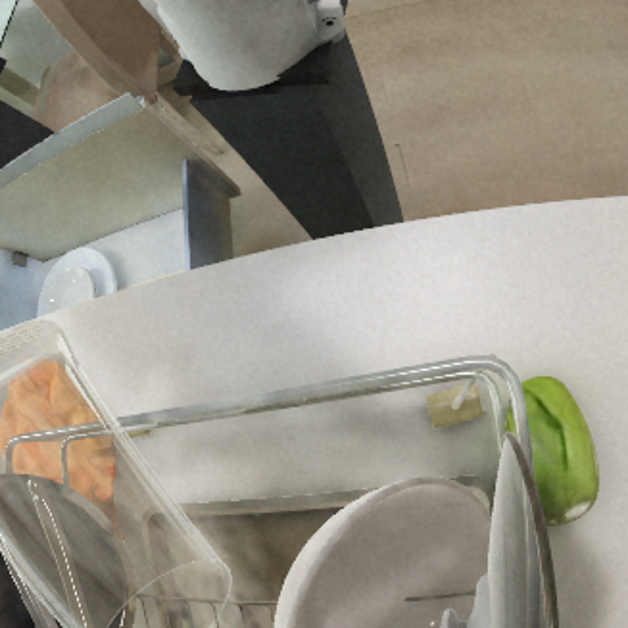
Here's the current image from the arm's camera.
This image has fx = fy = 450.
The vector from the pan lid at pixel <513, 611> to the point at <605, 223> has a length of 306 mm.
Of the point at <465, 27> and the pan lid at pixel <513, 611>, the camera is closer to the pan lid at pixel <513, 611>.
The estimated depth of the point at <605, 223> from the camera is 302 mm.
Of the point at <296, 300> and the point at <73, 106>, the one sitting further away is the point at <73, 106>.
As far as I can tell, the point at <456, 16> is 1362 mm from the camera.
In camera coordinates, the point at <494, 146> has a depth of 1236 mm.
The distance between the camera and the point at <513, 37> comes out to 1286 mm.
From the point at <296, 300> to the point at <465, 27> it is 1537 mm.
